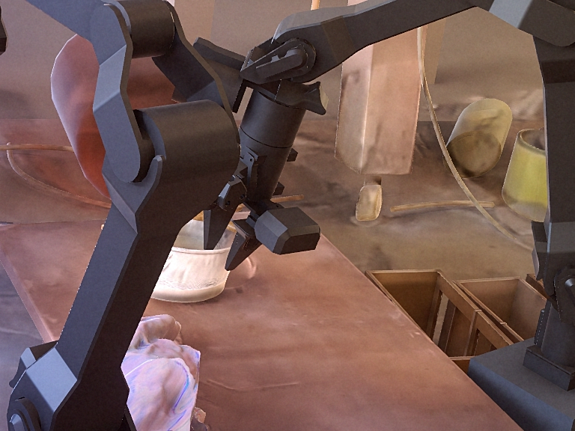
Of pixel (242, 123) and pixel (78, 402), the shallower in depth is pixel (78, 402).
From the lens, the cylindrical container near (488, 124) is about 312 cm away.
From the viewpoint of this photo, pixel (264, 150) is 145 cm away.
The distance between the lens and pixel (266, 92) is 144 cm.
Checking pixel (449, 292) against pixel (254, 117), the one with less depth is pixel (254, 117).
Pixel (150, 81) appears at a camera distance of 264 cm.
